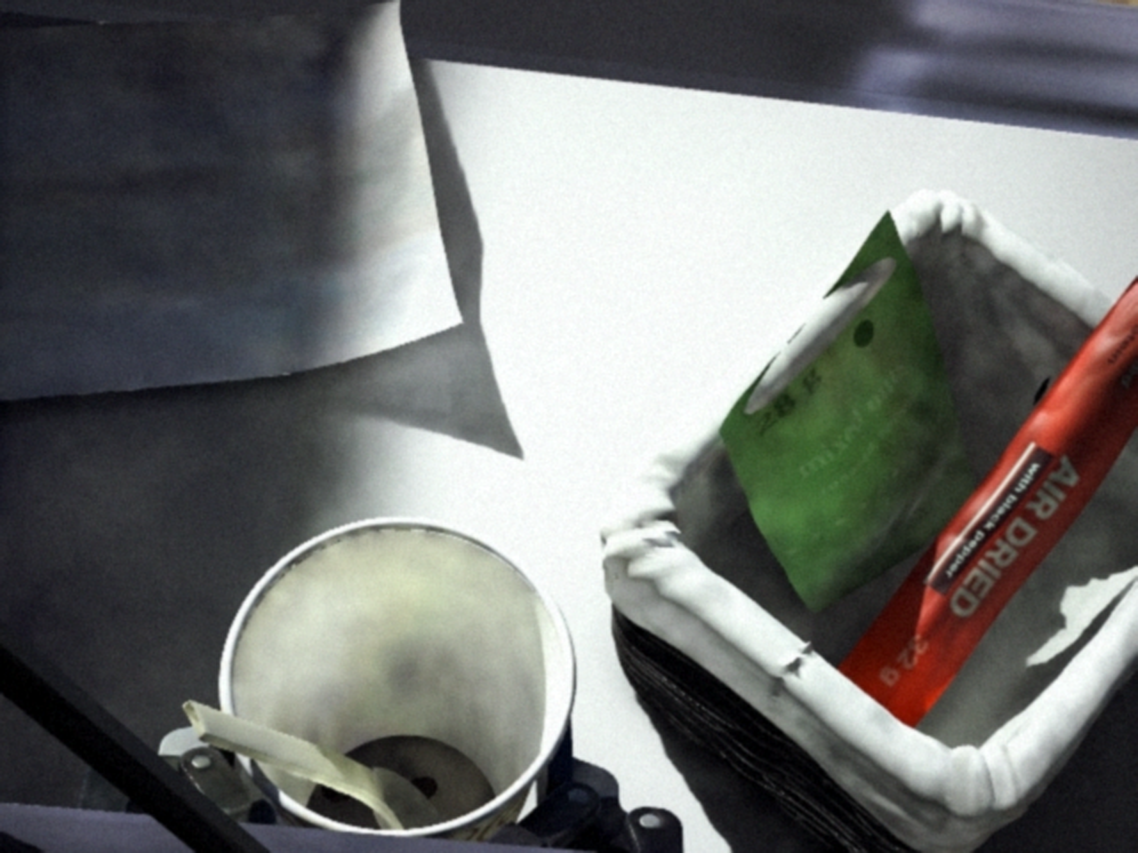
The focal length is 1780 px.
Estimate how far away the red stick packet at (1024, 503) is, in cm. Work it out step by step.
Actual size ≈ 3.0 cm
Opposite edges: (987, 475), (1065, 534)
Size in the image = √((1065 − 987)² + (534 − 475)²) = 98 px
Distance = focal length × actual size ÷ size in the image = 1780 × 3.0 ÷ 98 = 54.5 cm
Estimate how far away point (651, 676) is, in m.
0.551
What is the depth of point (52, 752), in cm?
54.0
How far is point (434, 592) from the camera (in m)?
0.488
